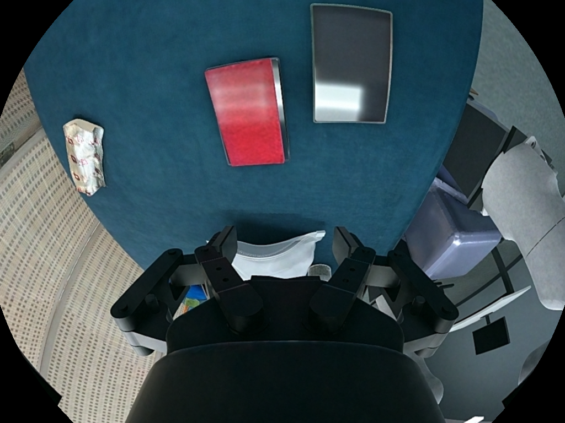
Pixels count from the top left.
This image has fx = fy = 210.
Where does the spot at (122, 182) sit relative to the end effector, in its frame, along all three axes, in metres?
0.291 m left, 0.029 m up and 0.145 m forward in the hand's frame.
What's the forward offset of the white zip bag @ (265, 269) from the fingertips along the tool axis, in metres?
Roughly 0.113 m.
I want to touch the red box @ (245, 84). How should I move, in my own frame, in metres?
Move 0.038 m left, 0.131 m up and 0.056 m forward.
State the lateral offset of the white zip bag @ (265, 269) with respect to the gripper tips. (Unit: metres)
From here, 0.029 m left.
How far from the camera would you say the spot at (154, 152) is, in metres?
Looks like 0.242 m.
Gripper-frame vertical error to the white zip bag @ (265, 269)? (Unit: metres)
For the arm to point straight at the white zip bag @ (265, 269), its up/down shift in the gripper frame is 0.105 m down.
